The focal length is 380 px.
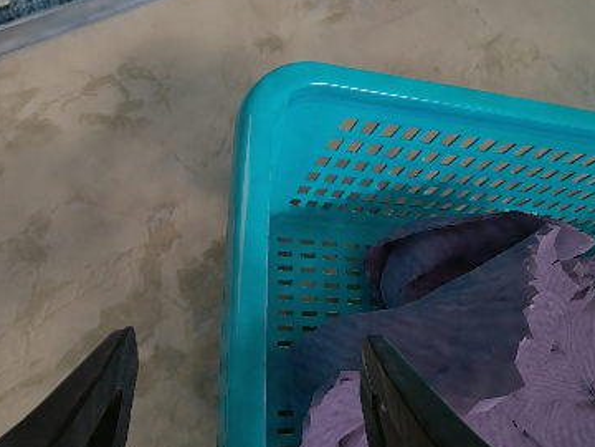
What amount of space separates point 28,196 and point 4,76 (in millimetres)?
81

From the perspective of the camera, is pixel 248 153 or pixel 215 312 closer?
pixel 248 153

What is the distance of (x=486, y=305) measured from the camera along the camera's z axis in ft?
0.562

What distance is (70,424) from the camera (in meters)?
0.060

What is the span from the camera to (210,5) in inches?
10.92

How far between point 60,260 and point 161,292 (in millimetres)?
59

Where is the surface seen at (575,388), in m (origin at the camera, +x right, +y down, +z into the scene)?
(0.150, 0.092, 0.250)

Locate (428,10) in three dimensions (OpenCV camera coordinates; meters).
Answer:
(0.108, -0.186, 0.361)

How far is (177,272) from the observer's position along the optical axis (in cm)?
21.6

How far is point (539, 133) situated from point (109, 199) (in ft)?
0.737

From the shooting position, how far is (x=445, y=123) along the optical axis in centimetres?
18.8

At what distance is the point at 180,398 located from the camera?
0.655ft

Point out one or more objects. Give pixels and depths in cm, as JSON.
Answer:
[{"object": "teal plastic basket", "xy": [266, 166], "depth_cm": 13.9}]

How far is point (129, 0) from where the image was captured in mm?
281

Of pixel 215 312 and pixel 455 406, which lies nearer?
pixel 455 406

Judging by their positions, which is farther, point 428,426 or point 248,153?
point 248,153

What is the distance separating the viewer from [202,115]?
25.0 cm

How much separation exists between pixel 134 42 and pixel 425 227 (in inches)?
8.67
